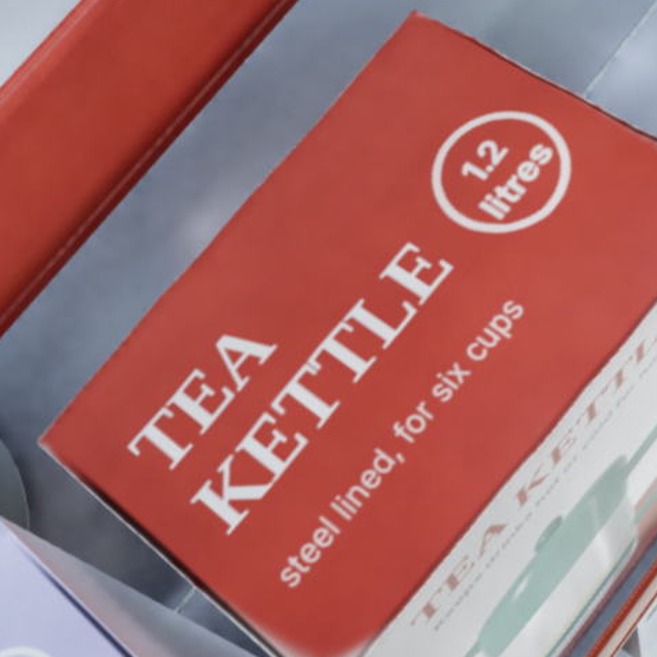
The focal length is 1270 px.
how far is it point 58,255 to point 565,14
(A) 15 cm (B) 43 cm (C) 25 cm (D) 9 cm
B

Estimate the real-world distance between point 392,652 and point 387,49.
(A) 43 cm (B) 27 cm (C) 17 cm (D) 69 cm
C

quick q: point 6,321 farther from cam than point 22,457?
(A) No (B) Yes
A

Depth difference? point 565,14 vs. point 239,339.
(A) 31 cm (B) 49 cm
A

